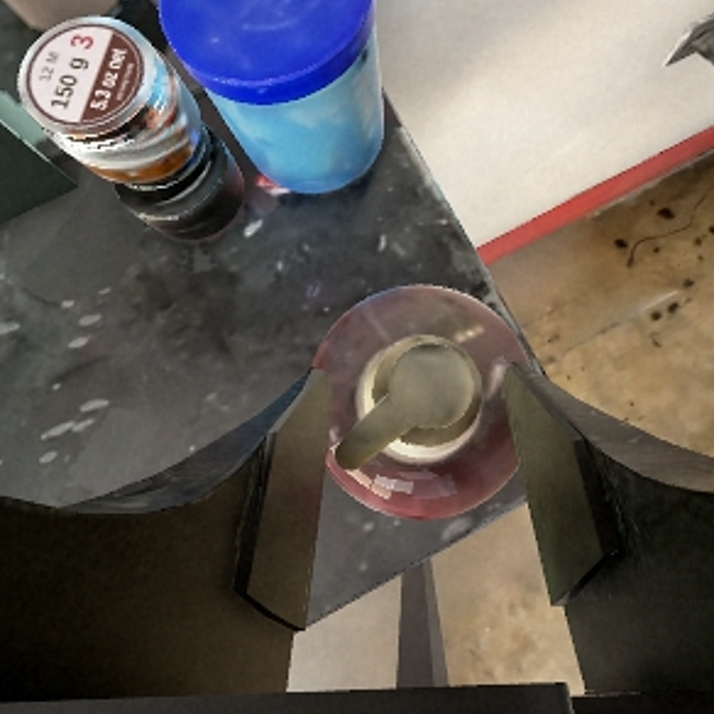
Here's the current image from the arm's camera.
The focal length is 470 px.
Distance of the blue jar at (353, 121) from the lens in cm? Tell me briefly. The blue jar at (353, 121) sits about 27.8 cm away.
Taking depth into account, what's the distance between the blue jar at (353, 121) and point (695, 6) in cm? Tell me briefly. Looks like 65.2 cm.
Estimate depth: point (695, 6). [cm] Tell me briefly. About 56.5 cm from the camera.
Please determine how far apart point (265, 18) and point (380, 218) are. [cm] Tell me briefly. Looks like 15.0 cm.
